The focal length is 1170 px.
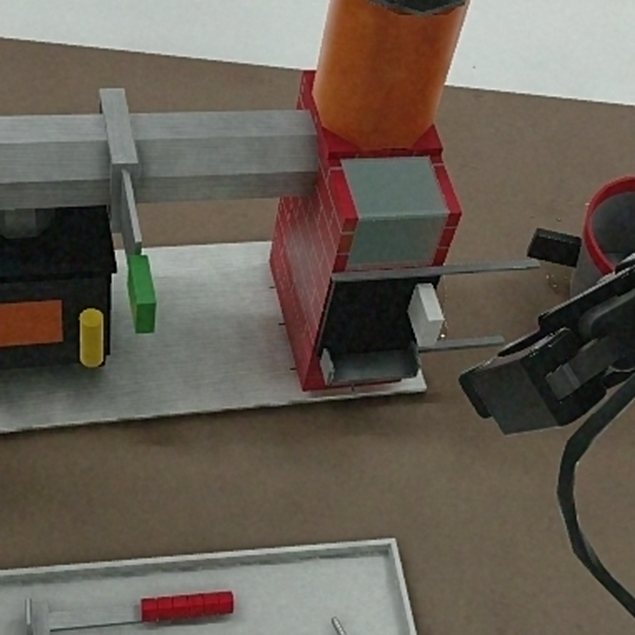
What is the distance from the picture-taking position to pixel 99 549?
0.793 m

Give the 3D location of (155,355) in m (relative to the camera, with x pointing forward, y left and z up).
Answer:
(0.893, 0.122, -0.030)

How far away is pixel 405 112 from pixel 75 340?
0.924 feet

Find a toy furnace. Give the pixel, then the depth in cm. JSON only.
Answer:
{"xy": [30, 210], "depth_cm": 77.9}

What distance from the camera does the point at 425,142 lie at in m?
0.791

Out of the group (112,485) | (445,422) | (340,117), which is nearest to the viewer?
(340,117)

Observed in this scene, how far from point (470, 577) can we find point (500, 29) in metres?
0.638

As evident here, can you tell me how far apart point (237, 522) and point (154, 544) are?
60mm

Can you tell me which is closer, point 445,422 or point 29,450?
point 29,450

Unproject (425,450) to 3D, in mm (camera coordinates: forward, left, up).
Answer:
(884, -83, -102)

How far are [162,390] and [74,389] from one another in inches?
2.51

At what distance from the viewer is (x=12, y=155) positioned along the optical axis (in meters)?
0.746

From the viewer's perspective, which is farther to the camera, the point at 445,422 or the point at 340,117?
the point at 445,422

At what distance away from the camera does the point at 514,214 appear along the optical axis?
41.80 inches

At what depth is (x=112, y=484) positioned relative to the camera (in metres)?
0.826

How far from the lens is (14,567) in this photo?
30.55 inches

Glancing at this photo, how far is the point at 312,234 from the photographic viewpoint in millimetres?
827

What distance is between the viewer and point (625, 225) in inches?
40.27
